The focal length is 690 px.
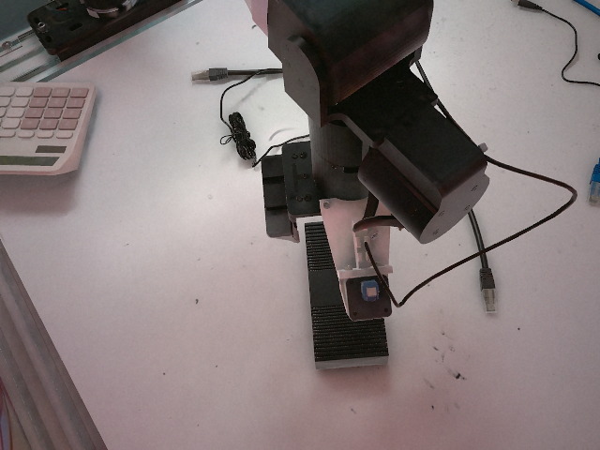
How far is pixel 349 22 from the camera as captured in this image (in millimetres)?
362

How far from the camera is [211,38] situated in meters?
0.83

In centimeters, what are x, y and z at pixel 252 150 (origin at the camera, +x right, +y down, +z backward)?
(-5.1, -8.1, -75.1)

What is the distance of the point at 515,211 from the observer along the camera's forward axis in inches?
27.55

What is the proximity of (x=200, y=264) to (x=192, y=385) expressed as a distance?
122 millimetres

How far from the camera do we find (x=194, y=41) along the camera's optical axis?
0.83m

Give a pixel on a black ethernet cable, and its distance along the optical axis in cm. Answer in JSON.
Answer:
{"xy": [470, 214], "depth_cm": 69.4}

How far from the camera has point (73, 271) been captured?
701 mm

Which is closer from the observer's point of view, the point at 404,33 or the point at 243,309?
the point at 404,33

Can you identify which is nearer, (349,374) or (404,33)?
(404,33)

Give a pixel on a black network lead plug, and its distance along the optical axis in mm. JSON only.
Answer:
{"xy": [488, 298], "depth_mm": 651}

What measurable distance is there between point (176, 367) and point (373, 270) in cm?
25.3

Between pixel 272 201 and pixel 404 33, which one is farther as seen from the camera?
pixel 272 201

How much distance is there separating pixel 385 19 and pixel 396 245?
352 mm

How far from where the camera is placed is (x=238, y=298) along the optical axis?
676 mm

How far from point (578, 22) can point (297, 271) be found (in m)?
0.45

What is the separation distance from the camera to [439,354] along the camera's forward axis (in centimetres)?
63.8

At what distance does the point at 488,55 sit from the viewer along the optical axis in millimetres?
792

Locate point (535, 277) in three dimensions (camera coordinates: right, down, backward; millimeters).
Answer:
(227, 50, -666)
